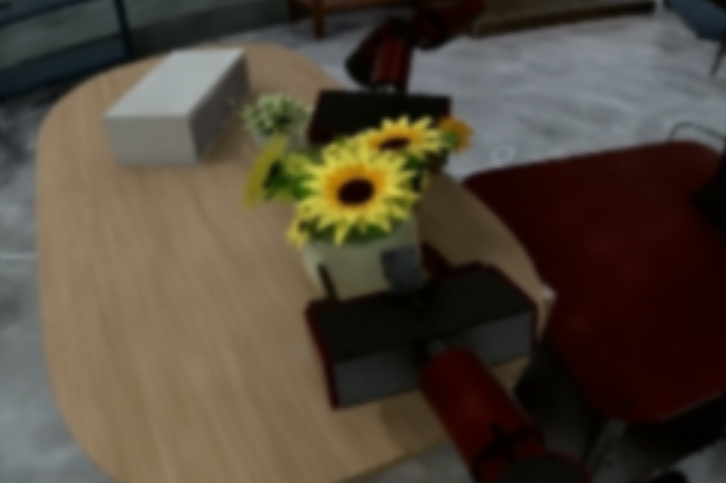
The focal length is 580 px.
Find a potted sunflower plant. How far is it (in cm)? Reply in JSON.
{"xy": [349, 244], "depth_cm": 51.4}
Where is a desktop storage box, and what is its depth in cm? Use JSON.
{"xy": [205, 82], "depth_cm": 80.3}
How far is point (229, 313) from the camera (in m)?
0.549
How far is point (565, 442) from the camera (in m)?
0.751
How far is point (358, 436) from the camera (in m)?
0.437
